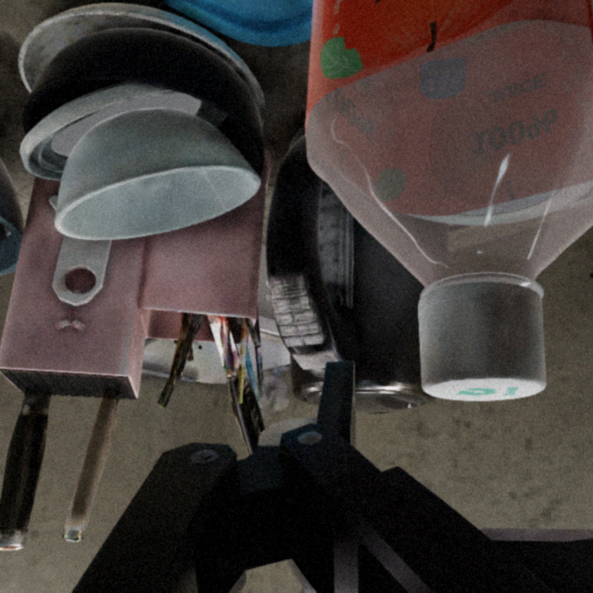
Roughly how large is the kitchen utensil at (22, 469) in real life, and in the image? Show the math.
Actual size ≈ 12.9 cm
Opposite edges: (6, 550), (38, 390)
Size in pixels = √((38 - 6)² + (550 - 390)²) = 163 px
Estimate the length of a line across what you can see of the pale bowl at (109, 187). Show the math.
Actual size ≈ 12.2 cm
Opposite edges: (59, 188), (241, 154)
Size in pixels = √((241 - 59)² + (188 - 154)²) = 185 px
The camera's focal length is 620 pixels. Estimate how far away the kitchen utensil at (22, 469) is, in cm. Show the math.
Depth = focal length × actual size / size in pixels = 620 × 12.9 / 163 = 49.1 cm
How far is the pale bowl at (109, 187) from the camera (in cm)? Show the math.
Depth = focal length × actual size / size in pixels = 620 × 12.2 / 185 = 40.9 cm
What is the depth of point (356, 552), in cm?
9.2
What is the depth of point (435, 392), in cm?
15.9
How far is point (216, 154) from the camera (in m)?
0.422
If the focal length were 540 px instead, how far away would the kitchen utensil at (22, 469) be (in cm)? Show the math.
Depth = focal length × actual size / size in pixels = 540 × 12.9 / 163 = 42.7 cm
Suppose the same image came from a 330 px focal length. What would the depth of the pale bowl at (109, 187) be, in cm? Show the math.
Depth = focal length × actual size / size in pixels = 330 × 12.2 / 185 = 21.8 cm
